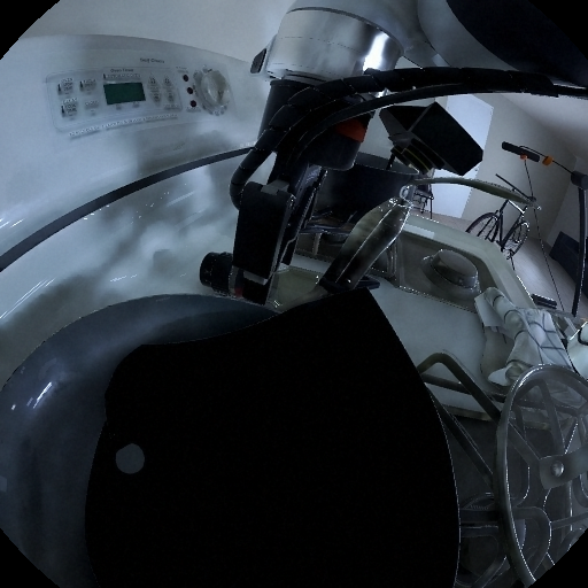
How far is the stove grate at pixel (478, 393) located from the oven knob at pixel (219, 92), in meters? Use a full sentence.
distance from the stove grate at pixel (478, 393) to the oven knob at pixel (219, 92) is roughly 0.381 meters
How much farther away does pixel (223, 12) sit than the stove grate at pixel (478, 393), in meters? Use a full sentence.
The camera's distance to pixel (223, 12) is greater than its distance to the stove grate at pixel (478, 393) by 0.256 meters.
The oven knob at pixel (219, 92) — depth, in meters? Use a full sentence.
From where the picture was taken, the oven knob at pixel (219, 92) is about 0.239 meters away.
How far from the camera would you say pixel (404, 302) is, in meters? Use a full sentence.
Measured from the camera, pixel (404, 302) is 0.290 meters away.
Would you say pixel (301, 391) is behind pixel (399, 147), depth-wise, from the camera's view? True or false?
False
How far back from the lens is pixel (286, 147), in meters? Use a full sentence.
The range from the camera to pixel (286, 147) is 0.143 meters.
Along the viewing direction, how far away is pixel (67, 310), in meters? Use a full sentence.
The camera depth at pixel (67, 310) is 0.181 meters.
